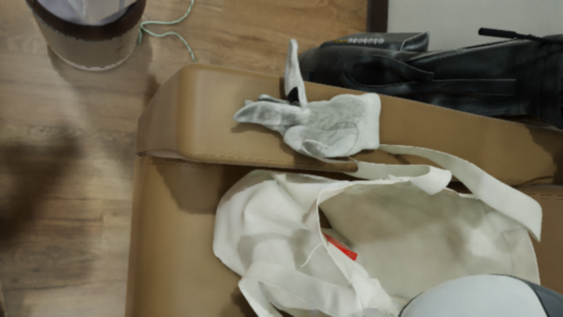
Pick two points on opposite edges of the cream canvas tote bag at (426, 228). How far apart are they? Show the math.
Physical size ~ 42.0 cm
Opposite edges: (214, 228), (541, 228)
Size in pixels = 541 - 214 = 327 px
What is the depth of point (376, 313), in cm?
41.8
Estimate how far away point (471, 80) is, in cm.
68.5
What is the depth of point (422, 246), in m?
0.59
